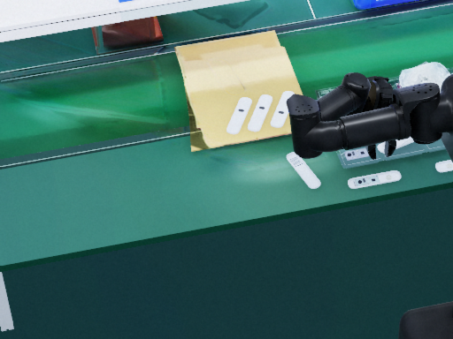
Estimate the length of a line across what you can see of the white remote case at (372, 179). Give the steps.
Physical size: about 15.2 cm
Edge pixels: (348, 184), (400, 174)
Size in the image = sqrt((400 - 348)^2 + (184 - 174)^2) = 53 px
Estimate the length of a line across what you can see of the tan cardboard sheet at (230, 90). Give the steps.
Physical size: about 33.4 cm
Edge pixels: (186, 98), (297, 80)
Size in the image = sqrt((297 - 186)^2 + (98 - 80)^2) = 112 px
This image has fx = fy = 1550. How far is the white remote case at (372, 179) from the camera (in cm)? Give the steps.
Distance = focal length * physical size / size in the image = 1550 * 15.2 / 53 = 444.5 cm
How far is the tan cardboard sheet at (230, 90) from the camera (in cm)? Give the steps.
Distance = focal length * physical size / size in the image = 1550 * 33.4 / 112 = 462.2 cm
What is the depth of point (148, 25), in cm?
471.2
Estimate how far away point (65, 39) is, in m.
4.768
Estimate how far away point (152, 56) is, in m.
4.753
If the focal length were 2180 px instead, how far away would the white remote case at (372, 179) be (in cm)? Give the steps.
Distance = focal length * physical size / size in the image = 2180 * 15.2 / 53 = 625.2 cm
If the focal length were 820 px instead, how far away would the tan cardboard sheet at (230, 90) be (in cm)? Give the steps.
Distance = focal length * physical size / size in the image = 820 * 33.4 / 112 = 244.5 cm
